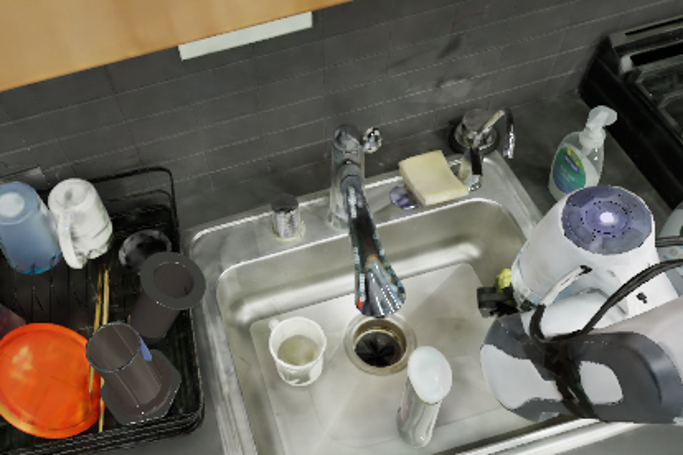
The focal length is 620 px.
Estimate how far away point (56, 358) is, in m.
0.82
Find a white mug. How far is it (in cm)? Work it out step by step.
Location: (88, 231)
Opposite edges: (64, 181), (94, 257)
Size in the image = √((94 − 64)² + (257 − 181)²) = 82 px
Actual size ≈ 11.8 cm
Depth = focal length × actual size / size in the image = 620 × 11.8 / 82 = 89.2 cm
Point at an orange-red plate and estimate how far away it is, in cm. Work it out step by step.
Location: (51, 371)
Opposite edges: (42, 323), (42, 436)
Size in the image = 436 − 323 = 113 px
Actual size ≈ 15.1 cm
Depth = focal length × actual size / size in the image = 620 × 15.1 / 113 = 82.8 cm
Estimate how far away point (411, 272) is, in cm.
106.5
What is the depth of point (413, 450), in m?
0.91
